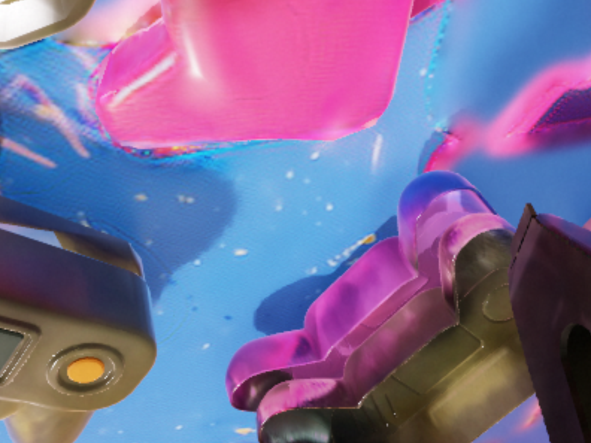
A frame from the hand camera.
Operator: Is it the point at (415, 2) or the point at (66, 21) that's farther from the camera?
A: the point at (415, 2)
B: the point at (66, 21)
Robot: A
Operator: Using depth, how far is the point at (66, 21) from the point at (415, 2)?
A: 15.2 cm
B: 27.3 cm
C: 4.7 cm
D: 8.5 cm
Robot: D
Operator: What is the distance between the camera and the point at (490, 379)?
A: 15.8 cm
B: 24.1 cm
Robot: B
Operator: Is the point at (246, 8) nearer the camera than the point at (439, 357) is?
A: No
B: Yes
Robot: B
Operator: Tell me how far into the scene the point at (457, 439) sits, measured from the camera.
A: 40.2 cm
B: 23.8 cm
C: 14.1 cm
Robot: B
